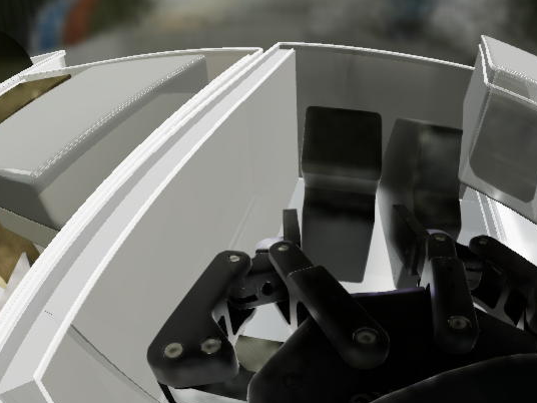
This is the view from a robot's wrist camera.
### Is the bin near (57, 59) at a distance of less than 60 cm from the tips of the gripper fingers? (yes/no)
Yes.

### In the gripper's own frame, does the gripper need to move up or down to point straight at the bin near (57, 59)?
Up.

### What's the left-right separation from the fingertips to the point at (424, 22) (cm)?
Right 7.8 cm.

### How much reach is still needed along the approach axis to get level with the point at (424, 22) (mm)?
Roughly 87 mm.

